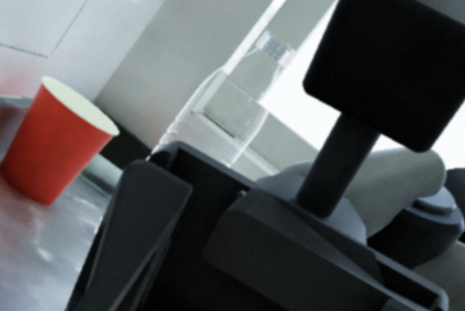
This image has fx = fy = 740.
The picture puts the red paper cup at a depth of five hundred ninety-four millimetres.
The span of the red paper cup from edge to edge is sixty-two millimetres.
